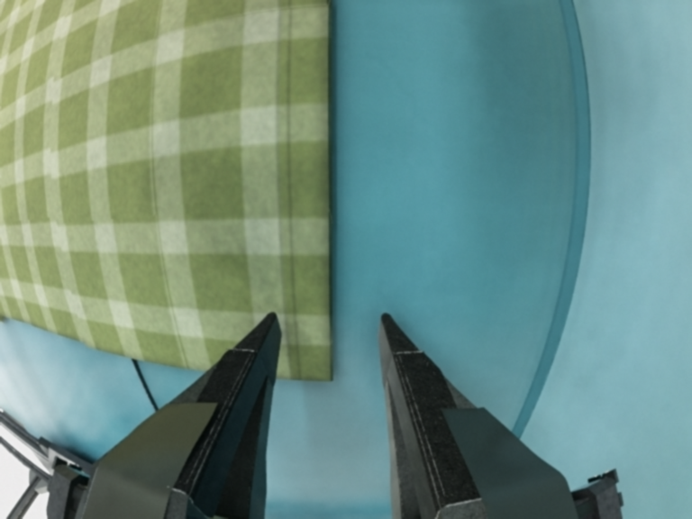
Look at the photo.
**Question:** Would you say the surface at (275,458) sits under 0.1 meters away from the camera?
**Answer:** No.

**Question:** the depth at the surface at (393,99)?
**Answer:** Approx. 0.098 meters.

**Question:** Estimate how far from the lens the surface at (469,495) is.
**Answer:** Approx. 0.038 meters.

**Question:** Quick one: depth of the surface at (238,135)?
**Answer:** Approx. 0.097 meters.

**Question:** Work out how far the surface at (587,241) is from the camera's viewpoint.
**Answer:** Approx. 0.091 meters.

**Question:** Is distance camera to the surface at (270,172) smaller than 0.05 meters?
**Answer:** No.

